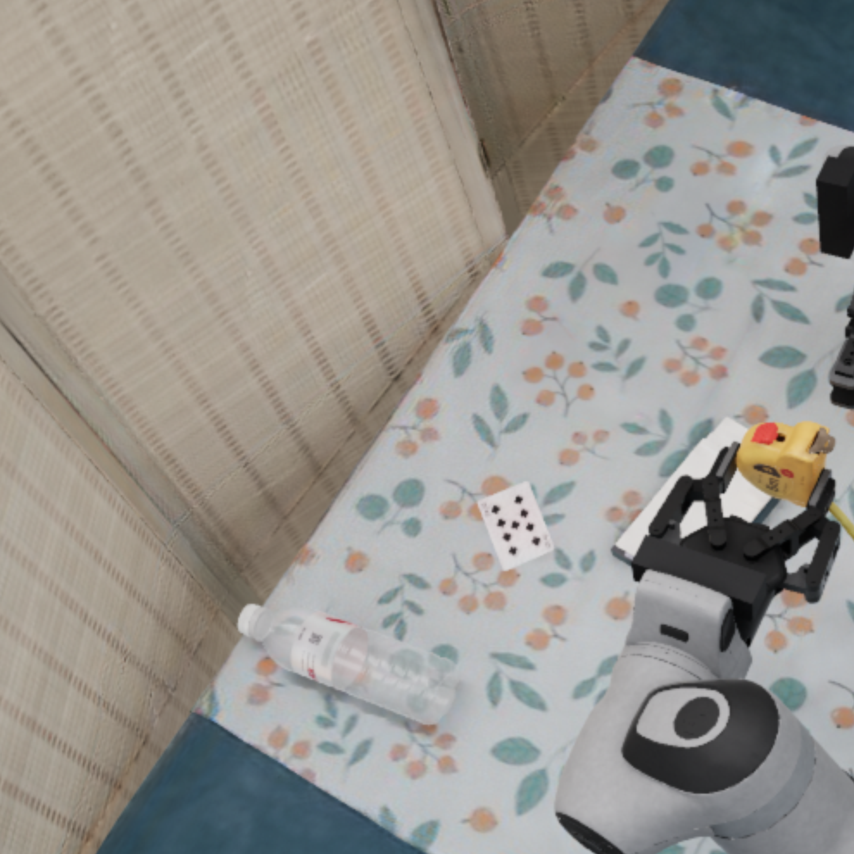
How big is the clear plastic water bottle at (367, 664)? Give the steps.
Actual size ~ 21.5 cm
Edge pixels: (250, 618), (454, 698)
Apparent size = sqrt((454 - 250)**2 + (698 - 618)**2) = 219 px
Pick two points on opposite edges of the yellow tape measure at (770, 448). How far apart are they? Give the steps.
Actual size ~ 6.5 cm
Edge pixels: (743, 436), (821, 472)
Apparent size = sqrt((821 - 743)**2 + (472 - 436)**2) = 86 px
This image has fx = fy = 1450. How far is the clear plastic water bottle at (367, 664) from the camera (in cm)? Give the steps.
Depth = focal length * actual size / apparent size = 1450 * 21.5 / 219 = 142.4 cm
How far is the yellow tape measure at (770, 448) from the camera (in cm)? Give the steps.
Depth = focal length * actual size / apparent size = 1450 * 6.5 / 86 = 109.6 cm
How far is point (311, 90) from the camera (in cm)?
131.5
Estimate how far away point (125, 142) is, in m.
1.246
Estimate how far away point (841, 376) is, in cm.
107.4
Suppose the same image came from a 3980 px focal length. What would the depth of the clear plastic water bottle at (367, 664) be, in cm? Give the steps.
Depth = focal length * actual size / apparent size = 3980 * 21.5 / 219 = 390.7 cm
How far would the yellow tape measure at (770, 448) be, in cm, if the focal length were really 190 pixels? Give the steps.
Depth = focal length * actual size / apparent size = 190 * 6.5 / 86 = 14.4 cm
